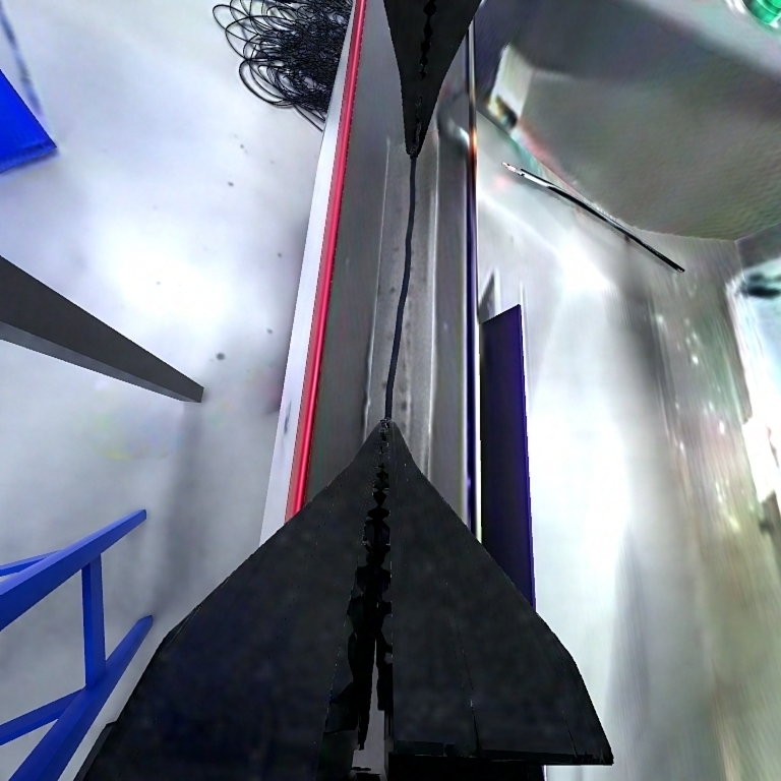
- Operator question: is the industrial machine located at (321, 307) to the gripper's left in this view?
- yes
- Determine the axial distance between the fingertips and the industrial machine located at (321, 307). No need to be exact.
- 3 inches
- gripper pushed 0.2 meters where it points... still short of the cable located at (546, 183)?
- no
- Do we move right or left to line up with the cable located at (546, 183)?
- right
